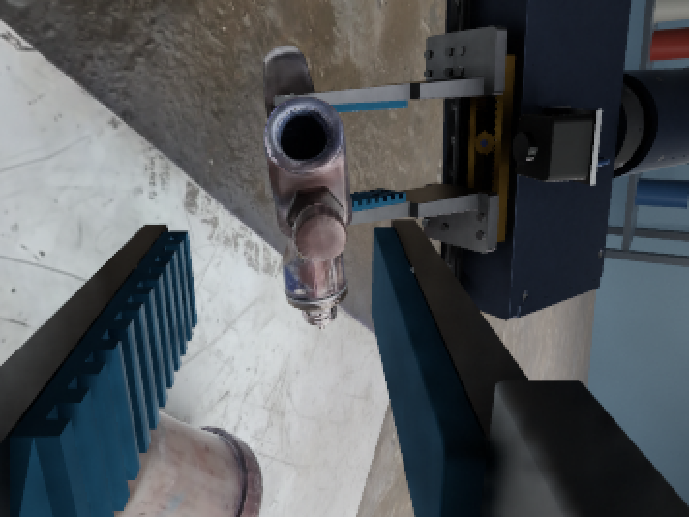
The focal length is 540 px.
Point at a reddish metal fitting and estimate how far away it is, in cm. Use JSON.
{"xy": [316, 233], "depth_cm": 11.7}
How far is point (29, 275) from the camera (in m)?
0.32
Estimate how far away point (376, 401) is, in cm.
74.4
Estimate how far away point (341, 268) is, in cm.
26.7
